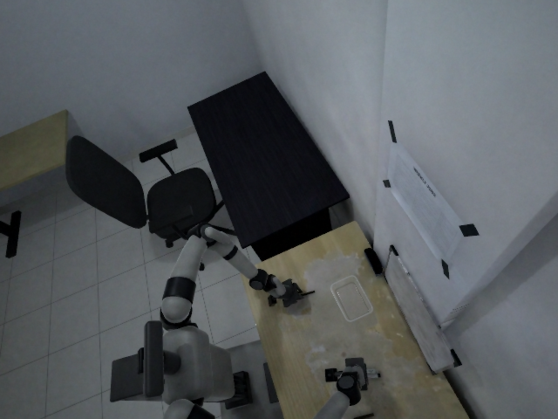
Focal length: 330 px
distance from the whiteboard eraser at (373, 264) to the translucent plastic container at (348, 304) is roughly 0.7 ft
distance from the surface at (200, 224) to the surface at (127, 270) is roughly 5.9 ft
distance from the surface at (286, 157) to the surface at (200, 286) is roughly 3.9 ft
distance from the surface at (192, 257) to the surface at (165, 231) is roughly 3.8 ft
In camera coordinates, the whiteboard eraser at (373, 264) has a depth of 4.6 ft.
